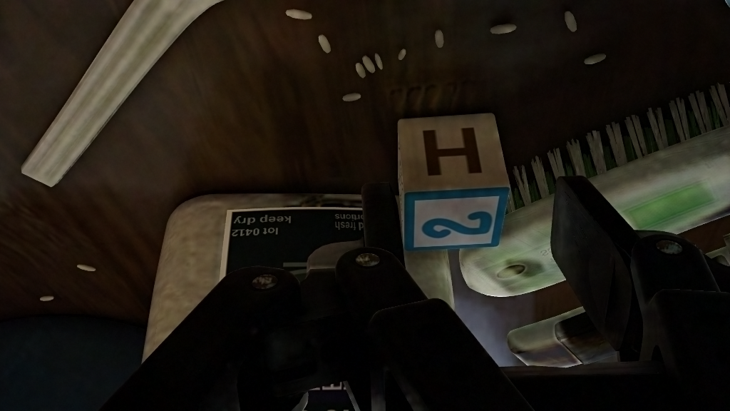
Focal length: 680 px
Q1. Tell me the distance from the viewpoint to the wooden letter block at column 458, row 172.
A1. About 19.6 cm

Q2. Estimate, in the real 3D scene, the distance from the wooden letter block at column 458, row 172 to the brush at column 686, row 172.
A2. About 6.5 cm

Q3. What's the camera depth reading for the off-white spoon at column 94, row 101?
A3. About 19.7 cm

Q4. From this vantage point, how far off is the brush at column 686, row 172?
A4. About 19.4 cm

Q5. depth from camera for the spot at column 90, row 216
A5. About 24.7 cm

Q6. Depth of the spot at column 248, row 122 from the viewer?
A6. About 21.2 cm

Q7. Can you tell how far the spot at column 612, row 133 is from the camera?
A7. About 21.7 cm

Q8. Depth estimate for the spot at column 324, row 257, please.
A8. About 13.5 cm

